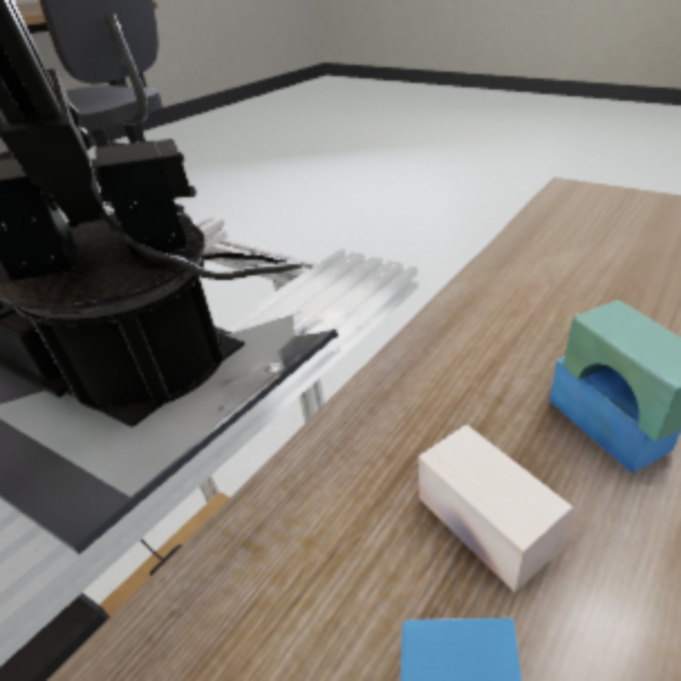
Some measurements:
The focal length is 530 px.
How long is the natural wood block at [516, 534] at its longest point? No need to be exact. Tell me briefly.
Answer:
Best guess, 0.07 meters.
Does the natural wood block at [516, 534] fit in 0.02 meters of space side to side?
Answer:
No.
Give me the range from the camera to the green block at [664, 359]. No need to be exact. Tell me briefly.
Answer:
I'd say 0.22 meters.
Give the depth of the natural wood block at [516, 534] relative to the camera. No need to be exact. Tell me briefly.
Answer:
It's about 0.19 meters away.
